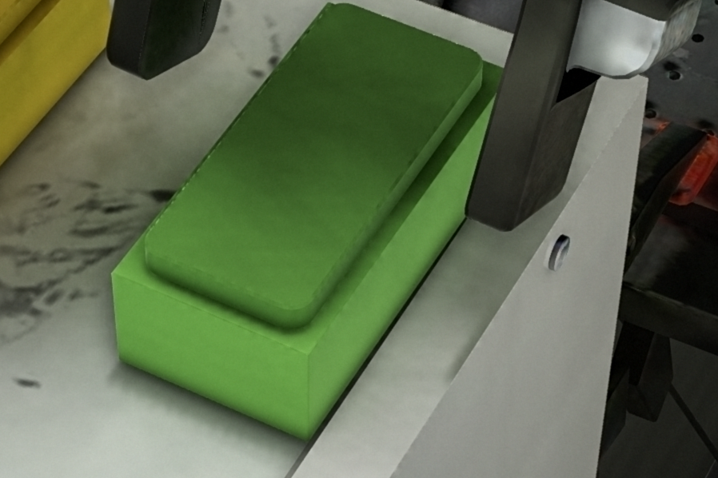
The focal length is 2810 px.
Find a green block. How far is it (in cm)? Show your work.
Pixel: (242, 315)
Edges: (187, 389), (434, 35)
Span in the image = √((434 - 187)² + (389 - 35)²) = 432 px
Physical span ≈ 6.6 cm
Distance = focal length · physical span / span in the image = 2810 · 6.6 / 432 = 42.9 cm
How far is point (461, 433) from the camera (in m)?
0.424
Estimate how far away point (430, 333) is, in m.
0.414
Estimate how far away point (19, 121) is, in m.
0.438
